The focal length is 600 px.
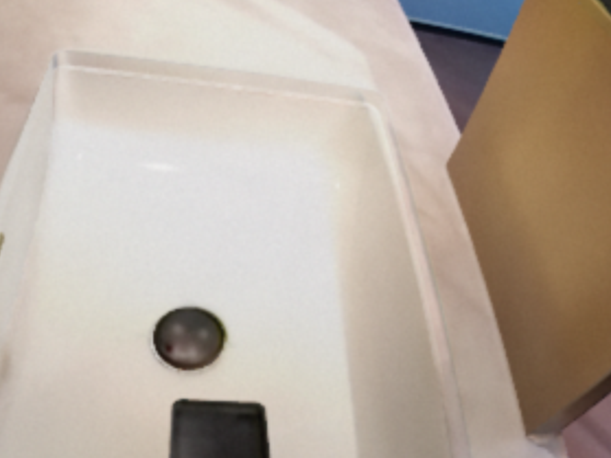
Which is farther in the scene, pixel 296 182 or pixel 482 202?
pixel 296 182

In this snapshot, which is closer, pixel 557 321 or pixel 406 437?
pixel 557 321

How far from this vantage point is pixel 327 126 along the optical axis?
693 millimetres

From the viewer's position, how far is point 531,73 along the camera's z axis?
0.46 metres

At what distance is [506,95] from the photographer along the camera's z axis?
500 mm

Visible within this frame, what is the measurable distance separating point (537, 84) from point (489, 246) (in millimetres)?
145

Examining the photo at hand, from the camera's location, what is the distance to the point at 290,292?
2.015 feet

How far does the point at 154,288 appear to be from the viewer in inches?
22.70

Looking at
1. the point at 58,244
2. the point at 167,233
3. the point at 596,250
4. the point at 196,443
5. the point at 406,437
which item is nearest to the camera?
the point at 196,443

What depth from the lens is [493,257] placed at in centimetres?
50.7

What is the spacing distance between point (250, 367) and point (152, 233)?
17.8 cm

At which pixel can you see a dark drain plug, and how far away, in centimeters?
(193, 338), 54.2 centimeters

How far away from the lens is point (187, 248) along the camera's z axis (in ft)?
2.01

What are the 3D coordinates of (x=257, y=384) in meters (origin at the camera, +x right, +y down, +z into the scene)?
(-0.041, 0.144, 0.539)

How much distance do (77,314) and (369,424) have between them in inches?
11.38

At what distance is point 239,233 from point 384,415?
0.811ft

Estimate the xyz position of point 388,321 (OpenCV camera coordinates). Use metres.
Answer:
(0.081, 0.088, 0.566)

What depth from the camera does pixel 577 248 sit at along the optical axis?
0.40 meters
